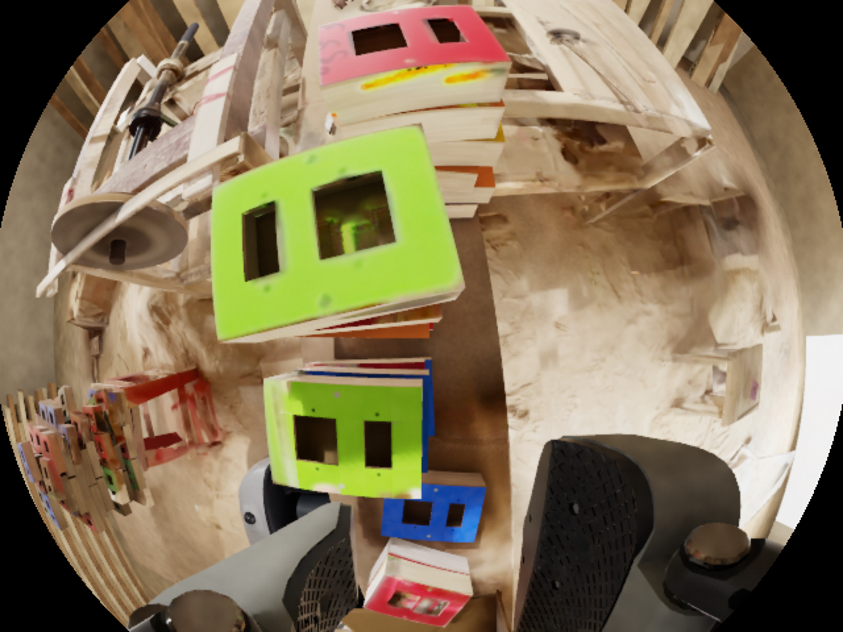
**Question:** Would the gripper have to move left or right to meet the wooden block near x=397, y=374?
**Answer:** My answer: left.

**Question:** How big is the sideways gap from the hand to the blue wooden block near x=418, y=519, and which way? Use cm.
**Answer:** Roughly 0.9 cm to the left for the blue wooden block near x=418, y=519.

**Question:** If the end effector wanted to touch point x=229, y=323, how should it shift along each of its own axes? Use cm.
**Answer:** The fingertips will meet point x=229, y=323 after a gripper-frame move of 8.9 cm to the left, 5.3 cm up and 4.7 cm forward.

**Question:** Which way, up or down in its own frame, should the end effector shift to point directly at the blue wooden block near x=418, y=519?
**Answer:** In the tool frame, the vertical direction toward the blue wooden block near x=418, y=519 is down.

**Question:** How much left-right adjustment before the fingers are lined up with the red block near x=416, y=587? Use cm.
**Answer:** It comes to 1.0 cm to the left.

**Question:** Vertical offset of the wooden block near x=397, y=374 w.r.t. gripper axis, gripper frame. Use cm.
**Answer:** I'd say 2.2 cm up.

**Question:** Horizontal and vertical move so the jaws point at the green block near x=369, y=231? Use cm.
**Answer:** Roughly 3.2 cm to the left and 10.4 cm up.

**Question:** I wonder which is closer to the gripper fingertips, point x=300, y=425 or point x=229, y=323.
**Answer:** Closer one's point x=229, y=323.

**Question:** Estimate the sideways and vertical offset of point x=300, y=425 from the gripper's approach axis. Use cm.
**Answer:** To center point x=300, y=425 on the tool axis, the gripper moves 10.2 cm to the left and 2.3 cm down.

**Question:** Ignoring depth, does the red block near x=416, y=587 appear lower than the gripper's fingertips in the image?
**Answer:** Yes.

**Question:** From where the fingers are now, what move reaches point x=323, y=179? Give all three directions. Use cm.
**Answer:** Estimate: 4.8 cm to the left, 11.6 cm up and 4.5 cm forward.

